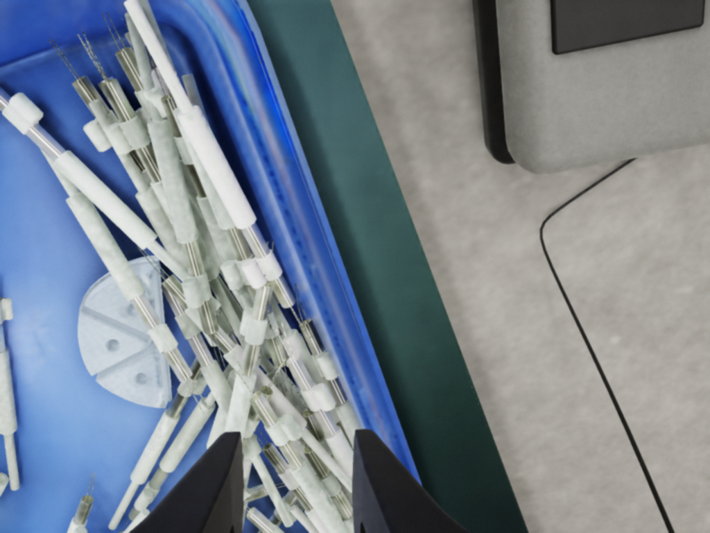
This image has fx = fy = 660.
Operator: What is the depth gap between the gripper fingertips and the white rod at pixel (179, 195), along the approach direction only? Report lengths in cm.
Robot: Still 4.8 centimetres.
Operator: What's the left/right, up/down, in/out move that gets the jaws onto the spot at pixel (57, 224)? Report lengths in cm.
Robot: Looks like 5.7 centimetres left, 1.9 centimetres up and 6.4 centimetres forward.
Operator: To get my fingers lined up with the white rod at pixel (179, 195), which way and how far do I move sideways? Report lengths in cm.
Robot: Roughly 2.4 centimetres left for the white rod at pixel (179, 195).
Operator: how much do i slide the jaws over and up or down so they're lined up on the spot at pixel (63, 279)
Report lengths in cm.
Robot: Move 5.8 centimetres left and 0.5 centimetres up to align with the spot at pixel (63, 279).
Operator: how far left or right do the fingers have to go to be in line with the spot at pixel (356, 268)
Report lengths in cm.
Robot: Maybe 1.5 centimetres right.
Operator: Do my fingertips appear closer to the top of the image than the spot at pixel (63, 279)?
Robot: No.
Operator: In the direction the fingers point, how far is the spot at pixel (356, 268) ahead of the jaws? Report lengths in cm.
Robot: That'd be 6.7 centimetres.
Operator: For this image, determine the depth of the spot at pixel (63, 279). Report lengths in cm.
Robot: It's roughly 16.5 centimetres from the lens.
